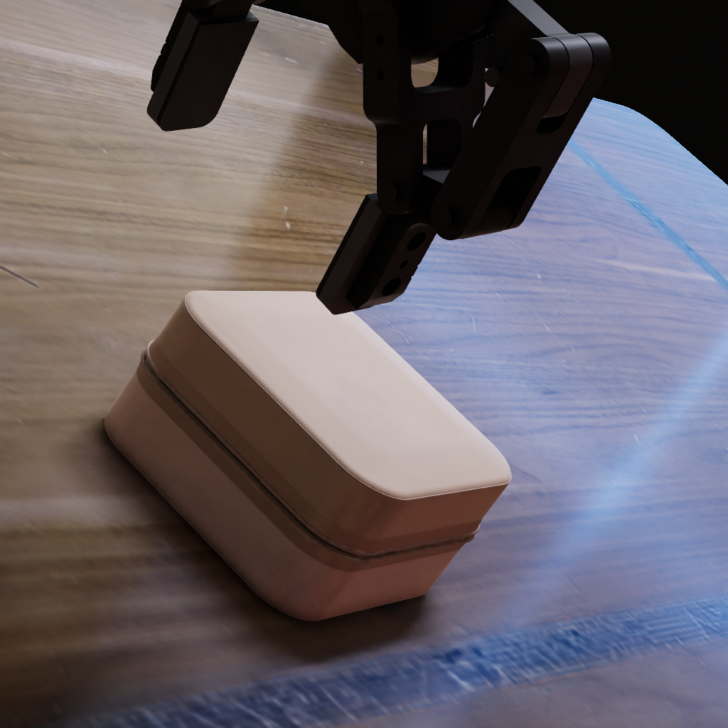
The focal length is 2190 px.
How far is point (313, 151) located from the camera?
3.416ft

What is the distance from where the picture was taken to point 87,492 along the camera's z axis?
0.640 m

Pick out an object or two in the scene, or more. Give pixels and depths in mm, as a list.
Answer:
- pink jewelry box (330, 414): 649 mm

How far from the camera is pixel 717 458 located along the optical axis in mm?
1014

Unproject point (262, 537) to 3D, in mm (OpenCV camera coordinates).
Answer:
(-30, 51, 645)

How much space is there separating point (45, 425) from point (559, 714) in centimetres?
18.9

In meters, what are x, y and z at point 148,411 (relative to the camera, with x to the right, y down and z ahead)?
(-0.066, 0.014, 0.665)

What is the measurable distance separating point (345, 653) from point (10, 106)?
0.309 m

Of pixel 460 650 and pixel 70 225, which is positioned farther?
pixel 70 225

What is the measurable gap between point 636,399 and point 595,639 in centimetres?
26.8

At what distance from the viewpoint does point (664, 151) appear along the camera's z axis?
4.955ft

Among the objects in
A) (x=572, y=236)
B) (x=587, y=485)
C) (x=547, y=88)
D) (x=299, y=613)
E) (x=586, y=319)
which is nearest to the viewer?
(x=547, y=88)

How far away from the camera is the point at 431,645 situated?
68.7 cm

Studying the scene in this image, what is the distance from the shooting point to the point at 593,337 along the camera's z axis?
1.057 meters

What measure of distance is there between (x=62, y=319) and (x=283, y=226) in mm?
217

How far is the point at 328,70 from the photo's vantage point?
1175 millimetres

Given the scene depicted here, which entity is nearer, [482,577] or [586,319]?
[482,577]

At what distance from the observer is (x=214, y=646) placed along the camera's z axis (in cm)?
61.0
